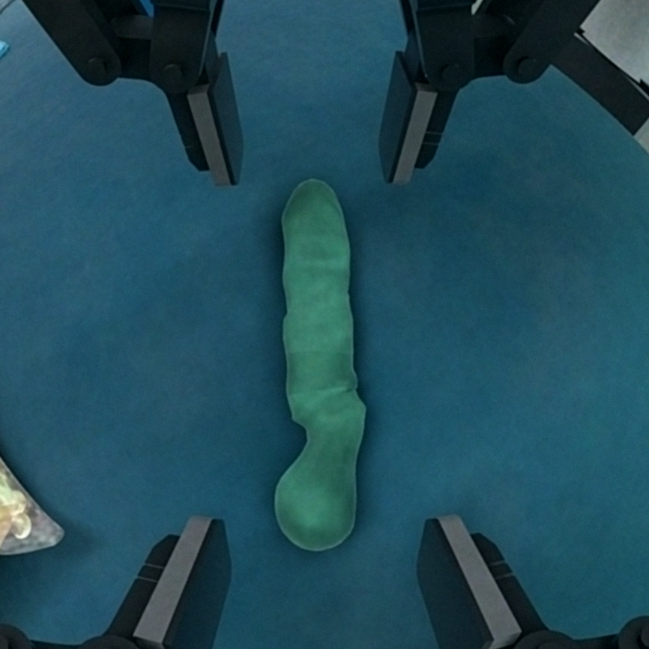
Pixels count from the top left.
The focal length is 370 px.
- Measure the spot at (303, 398) to the spot at (162, 610), straight line. [cm] No need to be exact.
- 7 cm or so.
- Measure the spot at (159, 127) to the spot at (285, 148), straight line. [cm] No need to be exact.
- 7 cm or so.
- Measure the spot at (619, 82) to the spot at (43, 414), straight line. [cm] No need to be exact.
- 51 cm or so.
- distance camera the spot at (285, 148)
[cm] No need to be exact.
- Close to 15 cm.
- Can you tell how far the spot at (162, 610) is from the camera? [cm] No need to be exact.
- It's about 4 cm away.
- between the spot at (303, 398) and the spot at (159, 127) which is further from camera
- The spot at (159, 127) is more distant.
- what depth is the spot at (619, 82) at
[cm] No need to be exact.
- I'd estimate 22 cm.
- Estimate depth: the spot at (43, 414). [cm] No need to be exact.
- Somewhere near 12 cm.
